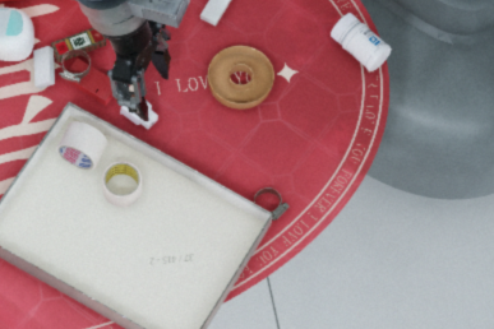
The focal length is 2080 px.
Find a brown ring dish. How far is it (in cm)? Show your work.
Location: (263, 68)
Edges: (206, 77), (274, 77)
Apparent span = 274 - 206 = 68 px
Actual span: about 8.5 cm
Distance from the camera = focal length * actual span / apparent span = 2080 * 8.5 / 68 = 260.0 cm
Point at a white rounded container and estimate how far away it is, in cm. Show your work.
Location: (9, 43)
Edges: (8, 7), (8, 60)
Apparent span = 60 - 7 = 53 px
Actual span: about 6.6 cm
Distance from the camera = focal length * actual span / apparent span = 2080 * 6.6 / 53 = 259.0 cm
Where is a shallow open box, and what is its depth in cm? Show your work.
Location: (197, 230)
Edges: (20, 169), (230, 289)
Apparent span = sqrt((230 - 20)^2 + (289 - 169)^2) = 242 px
Actual span: about 29.7 cm
Distance from the camera = focal length * actual span / apparent span = 2080 * 29.7 / 242 = 255.3 cm
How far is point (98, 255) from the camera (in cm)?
252.4
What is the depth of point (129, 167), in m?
2.54
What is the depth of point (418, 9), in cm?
282.9
